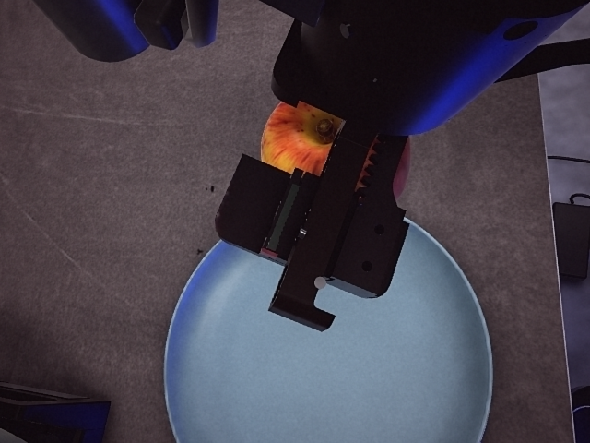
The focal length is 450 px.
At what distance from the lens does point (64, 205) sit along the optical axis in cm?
40.8

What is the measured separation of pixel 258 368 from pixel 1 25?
20.53 inches

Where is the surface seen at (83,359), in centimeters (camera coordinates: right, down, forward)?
(-16.3, 10.6, 34.7)

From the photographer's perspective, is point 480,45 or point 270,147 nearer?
point 480,45

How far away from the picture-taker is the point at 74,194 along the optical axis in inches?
16.10

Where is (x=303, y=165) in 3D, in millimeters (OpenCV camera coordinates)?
(4, -24, 198)

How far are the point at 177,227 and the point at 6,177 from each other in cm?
21.0

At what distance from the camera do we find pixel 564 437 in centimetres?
24.2

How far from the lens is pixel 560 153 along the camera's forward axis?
1041mm

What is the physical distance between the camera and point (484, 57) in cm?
9.3

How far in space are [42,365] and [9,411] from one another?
0.105 meters

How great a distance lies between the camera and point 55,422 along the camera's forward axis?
0.920ft

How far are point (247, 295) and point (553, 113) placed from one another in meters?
1.047

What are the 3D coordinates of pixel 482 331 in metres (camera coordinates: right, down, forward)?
(0.102, 0.060, 0.245)

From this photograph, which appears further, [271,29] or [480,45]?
[271,29]

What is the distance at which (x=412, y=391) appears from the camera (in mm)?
267

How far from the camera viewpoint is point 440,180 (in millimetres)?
311

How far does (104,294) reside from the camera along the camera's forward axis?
36.2cm

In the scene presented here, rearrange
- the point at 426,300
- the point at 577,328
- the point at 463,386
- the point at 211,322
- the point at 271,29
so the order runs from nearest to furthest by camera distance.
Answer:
the point at 463,386 → the point at 426,300 → the point at 211,322 → the point at 271,29 → the point at 577,328

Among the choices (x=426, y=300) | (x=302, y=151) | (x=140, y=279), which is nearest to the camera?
(x=302, y=151)

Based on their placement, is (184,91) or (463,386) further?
(184,91)

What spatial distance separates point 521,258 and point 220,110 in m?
0.262

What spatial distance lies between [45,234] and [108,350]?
0.132 meters
